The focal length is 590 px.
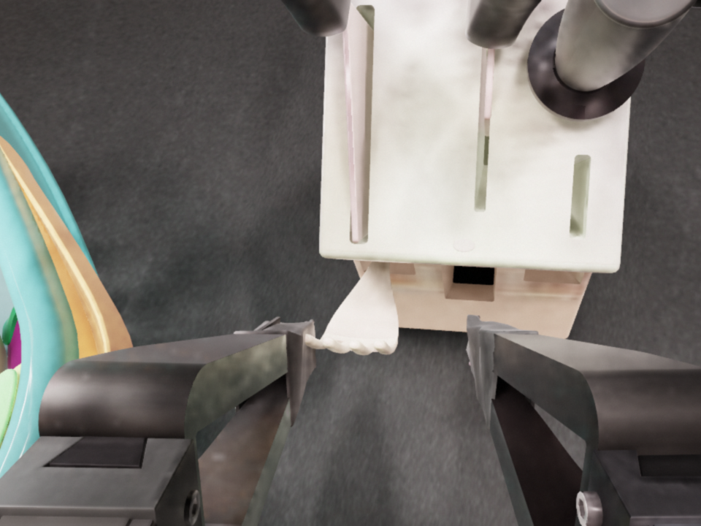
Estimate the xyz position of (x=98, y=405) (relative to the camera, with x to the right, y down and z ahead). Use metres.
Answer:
(-0.032, 0.018, 0.079)

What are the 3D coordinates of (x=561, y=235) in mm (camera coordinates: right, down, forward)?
(47, -6, 128)

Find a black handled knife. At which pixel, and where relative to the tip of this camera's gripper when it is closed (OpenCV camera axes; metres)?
(507, 16), offset (0.019, -0.063, -0.047)

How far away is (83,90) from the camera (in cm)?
33.6

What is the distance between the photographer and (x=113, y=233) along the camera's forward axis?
287 millimetres

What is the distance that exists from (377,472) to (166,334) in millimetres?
108

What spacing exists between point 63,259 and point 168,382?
2.75 inches

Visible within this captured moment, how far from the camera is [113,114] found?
32.3 cm

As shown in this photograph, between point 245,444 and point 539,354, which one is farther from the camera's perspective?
point 245,444

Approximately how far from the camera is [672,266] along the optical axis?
0.228 m

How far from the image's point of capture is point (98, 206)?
29.6 centimetres

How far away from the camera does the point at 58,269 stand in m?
0.133

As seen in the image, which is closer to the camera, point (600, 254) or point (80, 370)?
point (80, 370)

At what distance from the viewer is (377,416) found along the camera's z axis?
0.735 feet

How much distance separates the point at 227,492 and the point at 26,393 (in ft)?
0.131

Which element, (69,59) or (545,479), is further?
(69,59)

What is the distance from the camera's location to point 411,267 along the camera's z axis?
204 millimetres

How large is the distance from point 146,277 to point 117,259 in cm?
1.9
